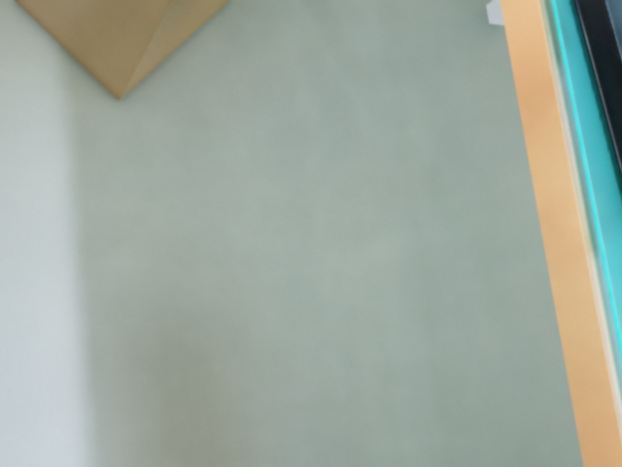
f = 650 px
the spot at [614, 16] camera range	0.27 m
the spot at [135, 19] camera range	0.76 m
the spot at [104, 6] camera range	0.77 m
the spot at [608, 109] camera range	0.27 m
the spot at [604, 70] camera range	0.27 m
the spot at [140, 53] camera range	0.81 m
